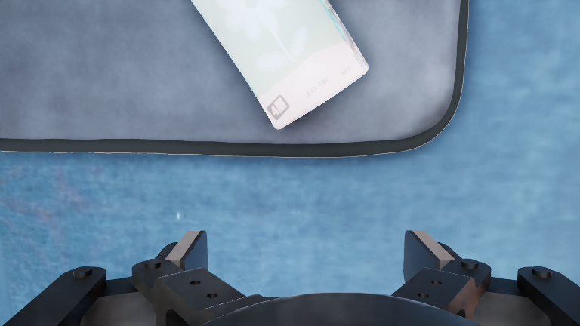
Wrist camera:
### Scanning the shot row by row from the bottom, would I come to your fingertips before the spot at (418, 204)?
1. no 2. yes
2

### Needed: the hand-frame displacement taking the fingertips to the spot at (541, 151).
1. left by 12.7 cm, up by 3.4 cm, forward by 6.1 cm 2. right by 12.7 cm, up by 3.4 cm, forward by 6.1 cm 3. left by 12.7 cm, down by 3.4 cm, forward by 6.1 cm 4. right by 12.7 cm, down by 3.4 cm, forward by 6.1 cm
2

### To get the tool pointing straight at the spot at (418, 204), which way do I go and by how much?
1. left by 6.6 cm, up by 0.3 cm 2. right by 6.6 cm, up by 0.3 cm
2

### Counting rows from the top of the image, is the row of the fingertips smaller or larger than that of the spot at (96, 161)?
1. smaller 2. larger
2

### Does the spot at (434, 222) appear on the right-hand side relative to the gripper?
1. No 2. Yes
2

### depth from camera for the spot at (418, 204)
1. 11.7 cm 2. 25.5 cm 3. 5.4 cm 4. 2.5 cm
2

